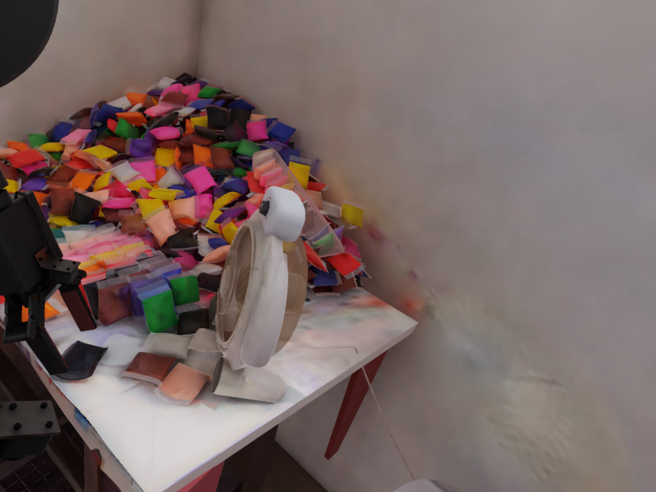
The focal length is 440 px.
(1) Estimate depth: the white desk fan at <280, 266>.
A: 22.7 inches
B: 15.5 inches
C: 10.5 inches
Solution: A
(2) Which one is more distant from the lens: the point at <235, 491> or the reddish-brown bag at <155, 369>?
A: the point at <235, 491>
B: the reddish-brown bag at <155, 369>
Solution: A
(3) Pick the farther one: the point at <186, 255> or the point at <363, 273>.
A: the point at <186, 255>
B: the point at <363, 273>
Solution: B
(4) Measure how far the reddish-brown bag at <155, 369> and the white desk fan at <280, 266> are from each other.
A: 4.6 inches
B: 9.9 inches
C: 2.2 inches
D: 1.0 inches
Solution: B
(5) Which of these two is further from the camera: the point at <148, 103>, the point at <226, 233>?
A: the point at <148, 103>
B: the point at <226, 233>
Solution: A
